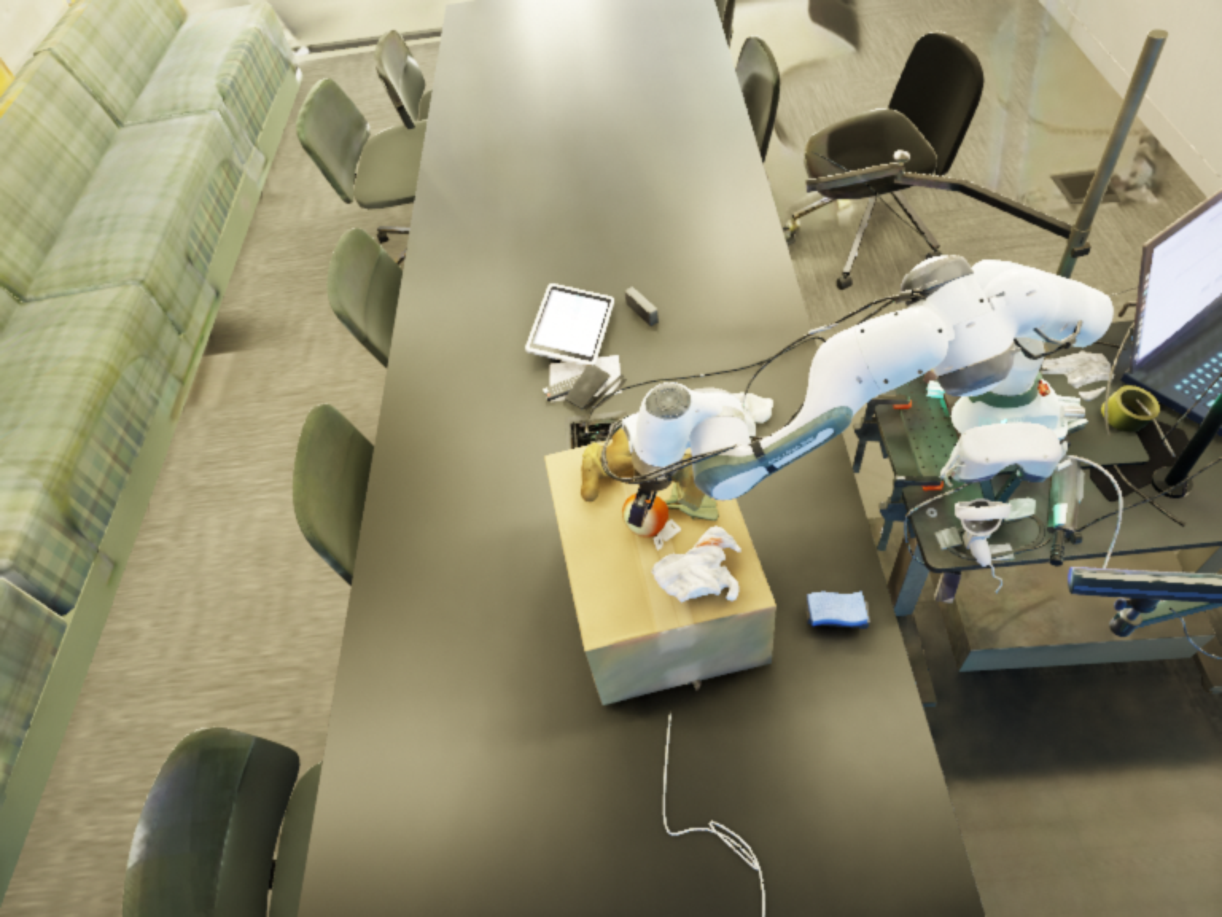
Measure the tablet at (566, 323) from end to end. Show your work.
Physical size ≈ 19.5 cm
Edges: (538, 316), (604, 333)
Size in pixels = √((604 - 538)² + (333 - 316)²) = 68 px
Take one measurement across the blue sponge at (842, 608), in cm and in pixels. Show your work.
Physical size ≈ 11.5 cm
Edges: (808, 608), (865, 608)
Size in pixels = 865 - 808 = 57 px
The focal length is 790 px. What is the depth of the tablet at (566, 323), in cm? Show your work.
Depth = focal length · physical size / size in pixels = 790 · 19.5 / 68 = 226.5 cm
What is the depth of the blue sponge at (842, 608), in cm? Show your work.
Depth = focal length · physical size / size in pixels = 790 · 11.5 / 57 = 159.4 cm
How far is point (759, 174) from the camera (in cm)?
264.6
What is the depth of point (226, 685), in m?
2.538
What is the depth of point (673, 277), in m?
2.389
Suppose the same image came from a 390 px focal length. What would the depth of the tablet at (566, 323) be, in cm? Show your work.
Depth = focal length · physical size / size in pixels = 390 · 19.5 / 68 = 111.8 cm
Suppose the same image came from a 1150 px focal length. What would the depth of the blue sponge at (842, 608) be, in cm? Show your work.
Depth = focal length · physical size / size in pixels = 1150 · 11.5 / 57 = 232.0 cm
